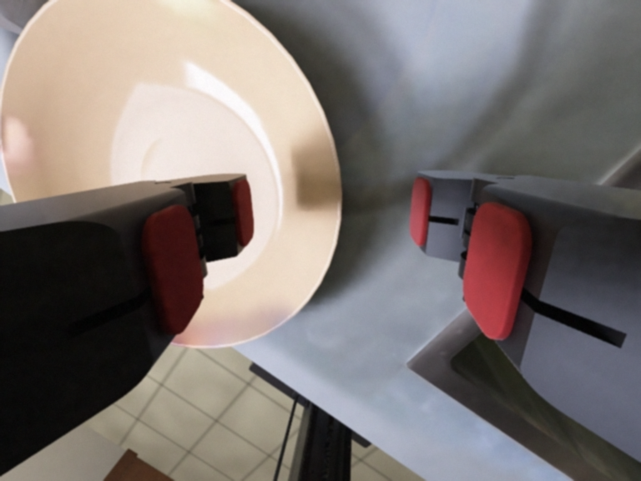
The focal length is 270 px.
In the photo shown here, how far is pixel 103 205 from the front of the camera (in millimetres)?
60

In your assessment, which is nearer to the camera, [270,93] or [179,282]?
[179,282]

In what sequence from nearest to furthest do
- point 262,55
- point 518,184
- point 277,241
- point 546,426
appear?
point 518,184, point 262,55, point 277,241, point 546,426

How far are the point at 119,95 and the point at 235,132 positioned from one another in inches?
3.42

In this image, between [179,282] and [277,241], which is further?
[277,241]

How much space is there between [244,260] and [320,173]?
10.6 centimetres

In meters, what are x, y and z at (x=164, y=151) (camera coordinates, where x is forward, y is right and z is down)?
(0.208, -0.123, -0.070)

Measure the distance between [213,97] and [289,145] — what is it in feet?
0.217

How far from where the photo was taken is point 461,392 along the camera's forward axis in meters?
0.240

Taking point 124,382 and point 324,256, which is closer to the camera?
point 124,382

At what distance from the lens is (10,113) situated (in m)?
0.180

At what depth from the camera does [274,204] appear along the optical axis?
20.9 cm

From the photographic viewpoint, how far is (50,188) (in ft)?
0.675

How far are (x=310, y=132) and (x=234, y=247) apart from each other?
8.4cm

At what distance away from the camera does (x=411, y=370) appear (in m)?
0.240

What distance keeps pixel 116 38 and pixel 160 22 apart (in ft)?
0.113

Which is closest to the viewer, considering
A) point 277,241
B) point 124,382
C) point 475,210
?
point 124,382

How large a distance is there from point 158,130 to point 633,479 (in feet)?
1.807

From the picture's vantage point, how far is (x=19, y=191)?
7.77 inches

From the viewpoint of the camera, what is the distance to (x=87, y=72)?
18.0 centimetres

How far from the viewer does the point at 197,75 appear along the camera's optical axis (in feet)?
0.592

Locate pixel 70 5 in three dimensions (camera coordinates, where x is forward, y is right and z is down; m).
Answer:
(0.153, -0.144, -0.135)

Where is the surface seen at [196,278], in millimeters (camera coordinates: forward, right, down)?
(87, -40, 12)
